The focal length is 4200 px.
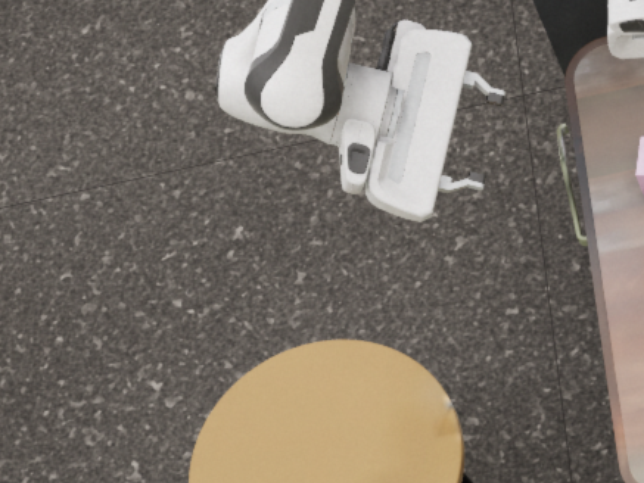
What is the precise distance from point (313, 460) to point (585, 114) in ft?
1.727

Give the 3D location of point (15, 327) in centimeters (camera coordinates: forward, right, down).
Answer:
(562.3, -41.0, 11.5)

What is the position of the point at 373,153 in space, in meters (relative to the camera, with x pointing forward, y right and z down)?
(4.390, 0.054, -0.092)

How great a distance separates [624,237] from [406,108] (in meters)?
0.371

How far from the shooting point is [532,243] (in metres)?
5.471

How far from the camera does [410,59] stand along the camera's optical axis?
4.399m

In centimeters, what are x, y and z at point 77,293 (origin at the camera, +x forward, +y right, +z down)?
(562.3, -32.7, 7.0)

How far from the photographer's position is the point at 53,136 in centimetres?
575.9

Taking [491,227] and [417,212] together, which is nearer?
[417,212]

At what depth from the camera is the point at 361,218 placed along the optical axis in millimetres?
5560

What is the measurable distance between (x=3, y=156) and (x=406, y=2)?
1.941 feet

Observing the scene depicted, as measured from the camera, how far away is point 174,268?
18.375 ft

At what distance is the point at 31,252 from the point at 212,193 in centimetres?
26.0

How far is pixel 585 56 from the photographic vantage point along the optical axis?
4766 mm

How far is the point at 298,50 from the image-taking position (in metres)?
4.218

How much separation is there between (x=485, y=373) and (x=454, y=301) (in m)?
0.119

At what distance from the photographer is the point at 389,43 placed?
173.79 inches

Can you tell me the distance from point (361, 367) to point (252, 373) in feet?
0.439

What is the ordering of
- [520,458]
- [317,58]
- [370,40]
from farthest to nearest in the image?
[370,40] → [520,458] → [317,58]

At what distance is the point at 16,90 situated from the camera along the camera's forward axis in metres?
5.813

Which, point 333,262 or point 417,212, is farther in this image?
point 333,262

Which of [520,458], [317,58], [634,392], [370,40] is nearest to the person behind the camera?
[317,58]

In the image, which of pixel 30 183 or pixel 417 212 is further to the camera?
pixel 30 183
